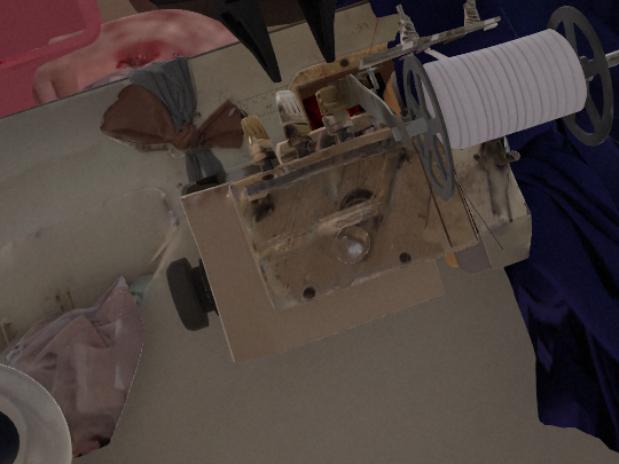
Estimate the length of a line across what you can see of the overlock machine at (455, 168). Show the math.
Physical size ~ 19.5 cm
Opposite edges: (360, 60), (529, 252)
Size in pixels = sqrt((529 - 360)**2 + (252 - 60)**2) = 256 px
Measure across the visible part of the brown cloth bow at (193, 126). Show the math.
Physical size ~ 12.7 cm
Opposite edges: (108, 107), (242, 138)
Size in pixels = sqrt((242 - 108)**2 + (138 - 107)**2) = 138 px
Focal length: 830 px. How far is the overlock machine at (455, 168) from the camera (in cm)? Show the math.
Depth = focal length * physical size / size in pixels = 830 * 19.5 / 256 = 63.2 cm
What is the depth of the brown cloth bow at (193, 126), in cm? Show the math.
Depth = focal length * physical size / size in pixels = 830 * 12.7 / 138 = 76.4 cm
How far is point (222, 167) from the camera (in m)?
0.781
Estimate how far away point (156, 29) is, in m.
1.146
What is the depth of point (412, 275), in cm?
62.8
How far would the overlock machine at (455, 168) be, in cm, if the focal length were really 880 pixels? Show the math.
Depth = focal length * physical size / size in pixels = 880 * 19.5 / 256 = 67.0 cm
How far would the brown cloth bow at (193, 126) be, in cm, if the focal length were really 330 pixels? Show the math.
Depth = focal length * physical size / size in pixels = 330 * 12.7 / 138 = 30.4 cm
